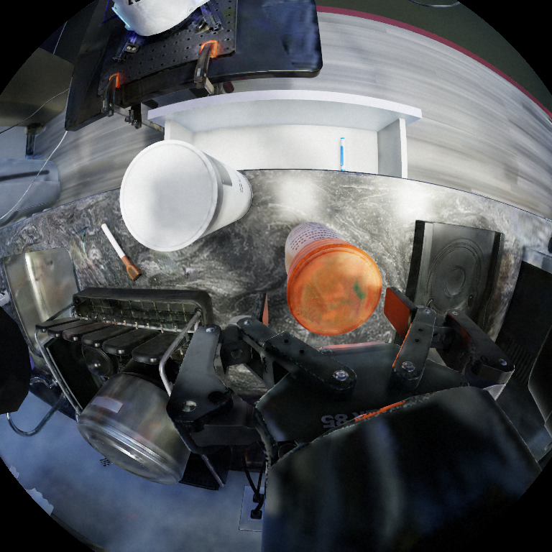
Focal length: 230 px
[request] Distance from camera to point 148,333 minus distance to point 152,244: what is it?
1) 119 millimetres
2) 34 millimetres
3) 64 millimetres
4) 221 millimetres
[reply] 1
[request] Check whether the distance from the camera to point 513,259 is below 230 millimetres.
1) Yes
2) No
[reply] 2
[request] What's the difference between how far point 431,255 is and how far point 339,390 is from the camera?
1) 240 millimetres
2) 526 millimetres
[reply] 1
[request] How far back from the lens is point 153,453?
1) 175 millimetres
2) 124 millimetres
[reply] 1
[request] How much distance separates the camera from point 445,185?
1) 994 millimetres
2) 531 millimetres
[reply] 1
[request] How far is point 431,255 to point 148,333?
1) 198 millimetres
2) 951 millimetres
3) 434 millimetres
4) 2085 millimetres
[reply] 3
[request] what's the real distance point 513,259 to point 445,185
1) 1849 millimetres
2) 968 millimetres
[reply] 2
